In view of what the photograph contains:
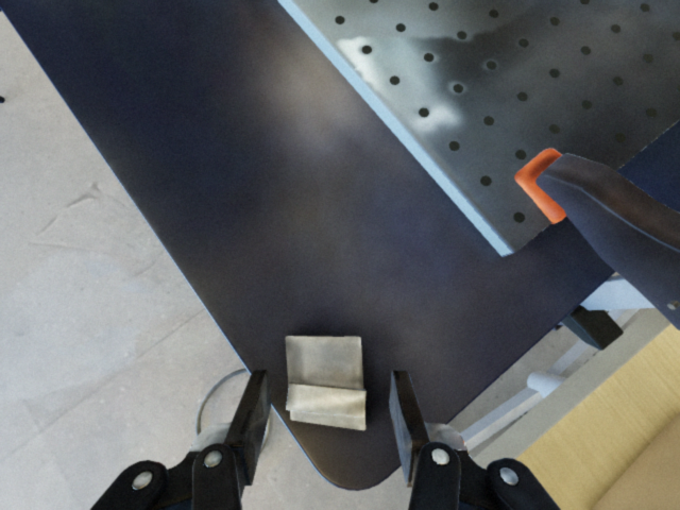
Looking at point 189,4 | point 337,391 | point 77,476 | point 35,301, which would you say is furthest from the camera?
point 35,301

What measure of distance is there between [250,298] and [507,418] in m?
0.836

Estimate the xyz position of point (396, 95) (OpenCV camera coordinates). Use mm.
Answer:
(32, -90, 176)

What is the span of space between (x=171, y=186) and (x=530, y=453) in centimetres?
28.5

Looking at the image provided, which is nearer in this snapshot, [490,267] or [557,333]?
[490,267]

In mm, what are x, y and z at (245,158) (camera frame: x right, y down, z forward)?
(-55, -56, 181)

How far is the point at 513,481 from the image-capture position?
0.089 meters

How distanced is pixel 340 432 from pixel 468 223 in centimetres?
12.9

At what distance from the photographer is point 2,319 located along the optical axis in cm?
93.5

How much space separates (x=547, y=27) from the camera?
7.30 inches

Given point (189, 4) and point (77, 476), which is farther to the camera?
point (77, 476)

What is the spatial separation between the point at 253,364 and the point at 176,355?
908 mm

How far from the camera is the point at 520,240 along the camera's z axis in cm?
16.0

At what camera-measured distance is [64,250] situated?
97.5 centimetres

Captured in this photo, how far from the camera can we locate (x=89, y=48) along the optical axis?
194mm

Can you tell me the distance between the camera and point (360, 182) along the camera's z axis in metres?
0.179

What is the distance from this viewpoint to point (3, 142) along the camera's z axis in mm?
1042

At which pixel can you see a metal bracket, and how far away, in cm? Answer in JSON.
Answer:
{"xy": [333, 395], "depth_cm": 14.8}
